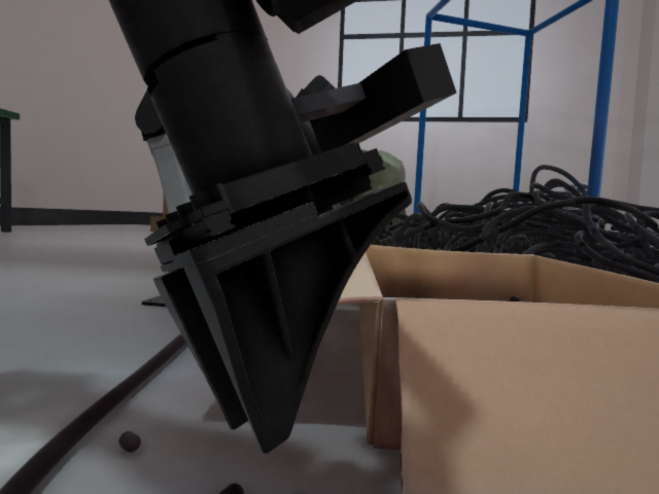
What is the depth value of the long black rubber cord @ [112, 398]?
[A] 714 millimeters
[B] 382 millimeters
B
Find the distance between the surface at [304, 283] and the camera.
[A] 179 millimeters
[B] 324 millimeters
A
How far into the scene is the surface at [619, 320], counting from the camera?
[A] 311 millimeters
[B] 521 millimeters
A
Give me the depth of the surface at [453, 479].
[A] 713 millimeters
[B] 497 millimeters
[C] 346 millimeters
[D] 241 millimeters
D
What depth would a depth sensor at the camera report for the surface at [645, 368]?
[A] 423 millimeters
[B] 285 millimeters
B
